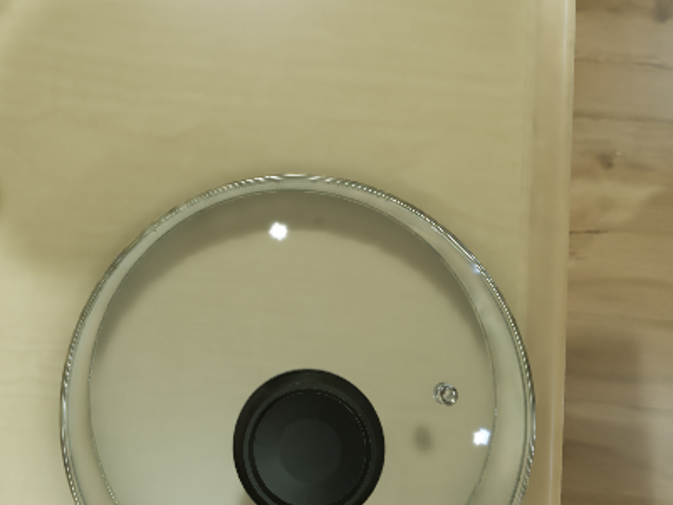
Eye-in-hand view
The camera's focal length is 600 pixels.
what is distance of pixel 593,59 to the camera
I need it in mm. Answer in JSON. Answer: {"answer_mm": 1140}
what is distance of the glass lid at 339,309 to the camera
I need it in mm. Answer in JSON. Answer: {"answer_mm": 254}
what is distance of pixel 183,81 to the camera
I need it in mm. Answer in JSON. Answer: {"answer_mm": 288}
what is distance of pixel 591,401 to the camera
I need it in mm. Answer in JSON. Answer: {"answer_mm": 1156}
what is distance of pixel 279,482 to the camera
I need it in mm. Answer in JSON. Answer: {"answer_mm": 219}
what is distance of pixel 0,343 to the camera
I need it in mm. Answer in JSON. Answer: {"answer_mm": 279}
